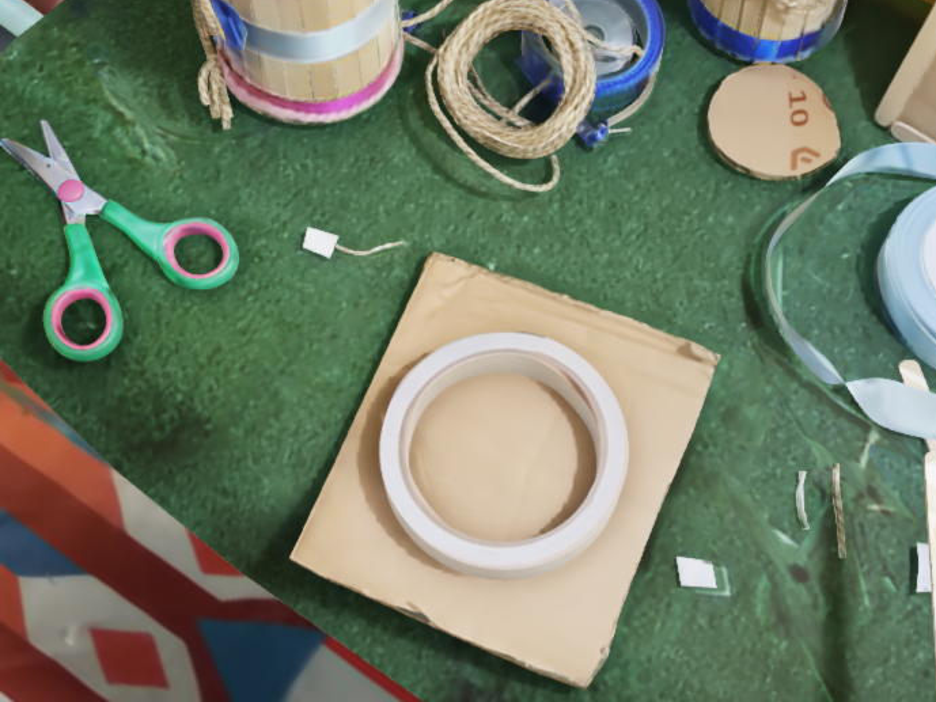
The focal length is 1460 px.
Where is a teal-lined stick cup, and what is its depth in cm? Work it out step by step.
Position in the image: (307, 10)
Edges: (195, 24), (401, 15)
Span in the image = √((401 − 195)² + (24 − 15)²) = 206 px
Physical span ≈ 8.9 cm
Depth = focal length × physical span ÷ span in the image = 1460 × 8.9 ÷ 206 = 63.1 cm
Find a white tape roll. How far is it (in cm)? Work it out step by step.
Position in the image: (404, 406)
Edges: (463, 572), (542, 335)
Span in the image = √((542 − 463)² + (572 − 335)²) = 250 px
Physical span ≈ 10.2 cm
Depth = focal length × physical span ÷ span in the image = 1460 × 10.2 ÷ 250 = 59.6 cm
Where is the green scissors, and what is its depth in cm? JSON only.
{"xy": [49, 170], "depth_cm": 64.3}
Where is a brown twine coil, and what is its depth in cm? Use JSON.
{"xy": [563, 29], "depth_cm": 63.8}
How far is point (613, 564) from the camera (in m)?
0.575
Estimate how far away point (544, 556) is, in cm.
55.7
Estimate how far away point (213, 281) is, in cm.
61.9
